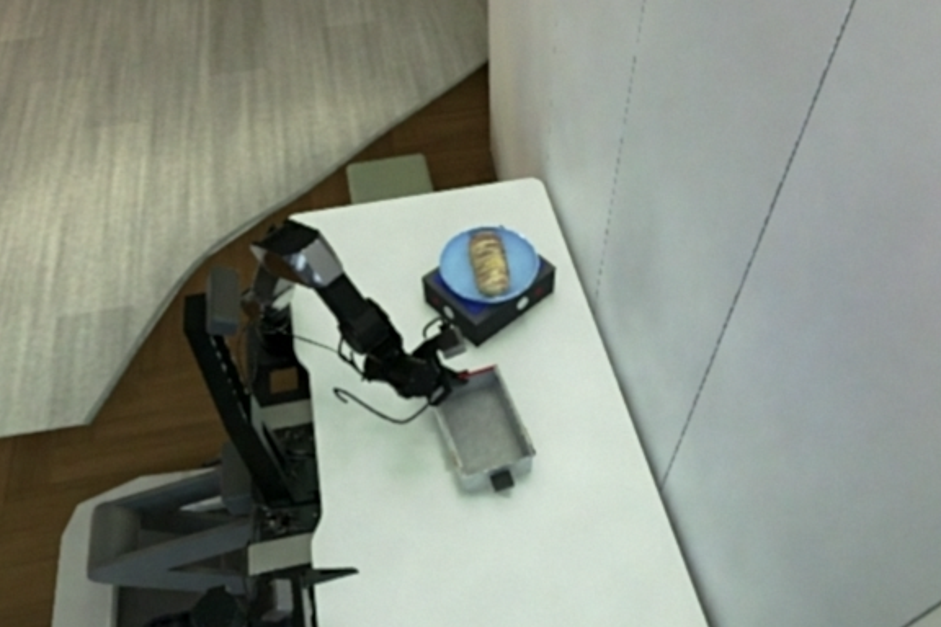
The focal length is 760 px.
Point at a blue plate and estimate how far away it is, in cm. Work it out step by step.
Location: (454, 270)
Edge pixels: (439, 263), (539, 263)
Apparent span = 539 − 439 = 100 px
Physical span ≈ 19.7 cm
Depth = focal length × physical span / apparent span = 760 × 19.7 / 100 = 149.7 cm
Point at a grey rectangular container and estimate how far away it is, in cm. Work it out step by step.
Location: (505, 443)
Edge pixels: (462, 370), (507, 489)
Apparent span = √((507 − 462)² + (489 − 370)²) = 127 px
Physical span ≈ 23.1 cm
Depth = focal length × physical span / apparent span = 760 × 23.1 / 127 = 138.2 cm
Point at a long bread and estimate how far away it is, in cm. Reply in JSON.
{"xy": [486, 250], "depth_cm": 147.4}
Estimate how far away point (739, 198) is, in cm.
85.0
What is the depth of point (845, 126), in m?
0.641
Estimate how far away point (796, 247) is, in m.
0.752
